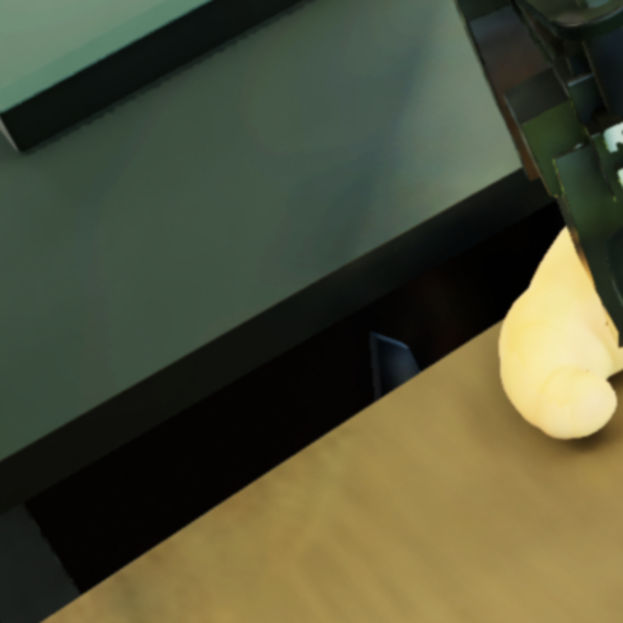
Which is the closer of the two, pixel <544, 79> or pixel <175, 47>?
pixel <544, 79>
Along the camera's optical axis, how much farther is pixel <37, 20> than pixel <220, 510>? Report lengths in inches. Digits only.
18.0
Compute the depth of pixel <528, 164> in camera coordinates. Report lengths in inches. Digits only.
12.8
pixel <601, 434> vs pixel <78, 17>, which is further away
pixel <78, 17>
